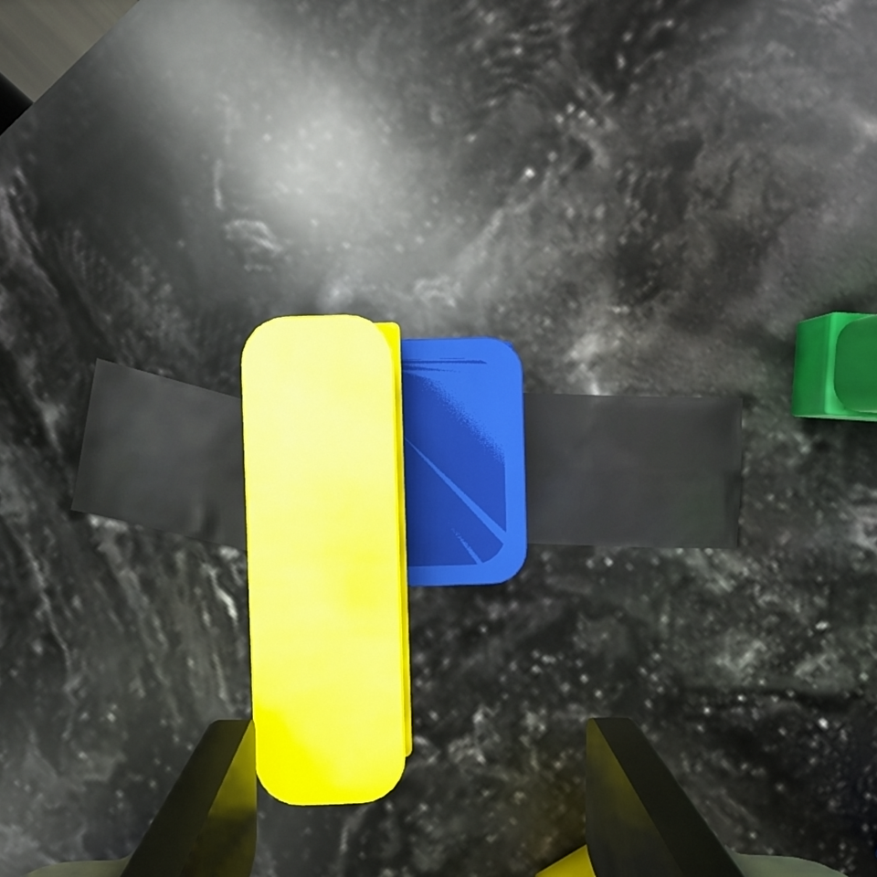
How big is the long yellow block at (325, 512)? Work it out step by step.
Physical size ≈ 9.1 cm
Endpoints: (319, 316), (334, 803)
Apparent size = √((334 - 319)² + (803 - 316)²) = 487 px
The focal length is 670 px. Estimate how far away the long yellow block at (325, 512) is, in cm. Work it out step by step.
Depth = focal length × physical size / apparent size = 670 × 9.1 / 487 = 12.5 cm
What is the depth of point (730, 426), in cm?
22.2
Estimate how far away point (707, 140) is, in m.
0.221
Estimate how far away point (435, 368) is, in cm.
16.2
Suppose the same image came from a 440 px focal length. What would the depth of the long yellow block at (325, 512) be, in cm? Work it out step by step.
Depth = focal length × physical size / apparent size = 440 × 9.1 / 487 = 8.2 cm
